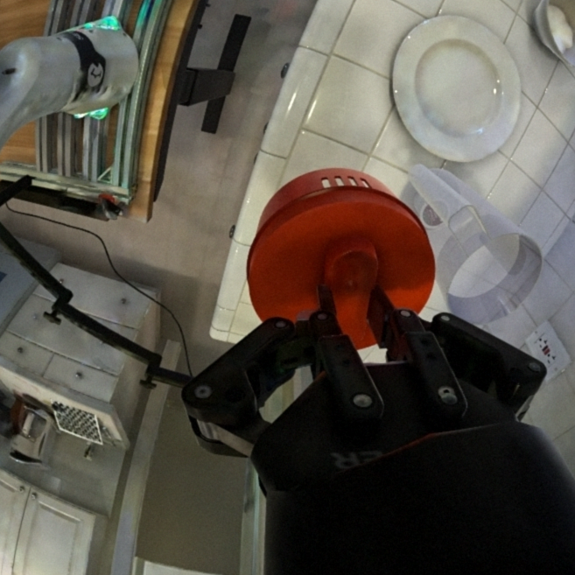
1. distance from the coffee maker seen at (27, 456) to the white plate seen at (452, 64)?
Looks like 2139 millimeters.
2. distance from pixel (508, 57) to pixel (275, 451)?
Looks like 494 millimeters.
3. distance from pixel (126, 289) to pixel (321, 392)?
Looks like 1791 millimeters.
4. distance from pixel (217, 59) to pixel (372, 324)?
Looks like 1299 millimeters.
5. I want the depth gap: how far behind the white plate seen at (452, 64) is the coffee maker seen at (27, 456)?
Around 670 millimeters deeper.
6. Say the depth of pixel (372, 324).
Roughly 156 millimeters from the viewpoint.
